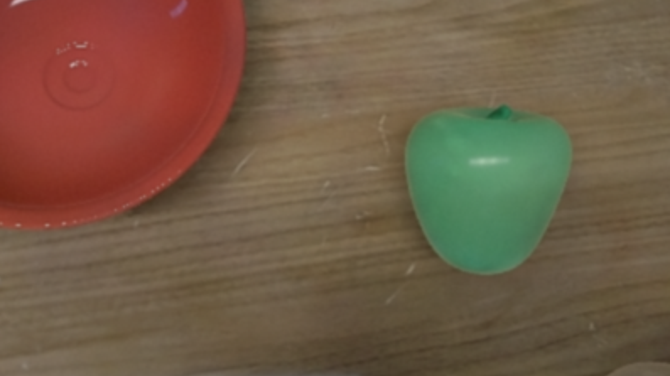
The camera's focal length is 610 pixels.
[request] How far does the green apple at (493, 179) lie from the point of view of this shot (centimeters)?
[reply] The green apple at (493, 179) sits about 23.8 cm away.
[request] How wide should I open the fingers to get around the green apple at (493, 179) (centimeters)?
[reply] I'd say 6.3 cm.
